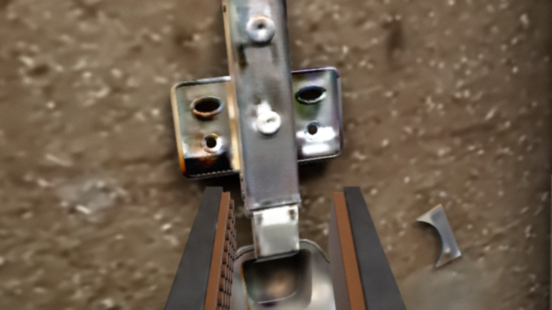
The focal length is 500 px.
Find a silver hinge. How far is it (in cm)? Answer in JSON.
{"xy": [256, 33], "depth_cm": 14.1}
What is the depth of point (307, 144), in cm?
16.4
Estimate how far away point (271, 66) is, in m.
0.146
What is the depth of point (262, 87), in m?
0.146
